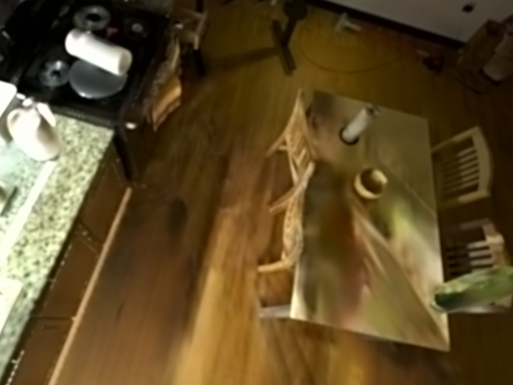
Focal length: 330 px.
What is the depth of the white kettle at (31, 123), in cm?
140.7
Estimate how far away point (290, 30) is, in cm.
300.7
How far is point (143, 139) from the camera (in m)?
1.97
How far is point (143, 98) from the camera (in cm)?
179.8
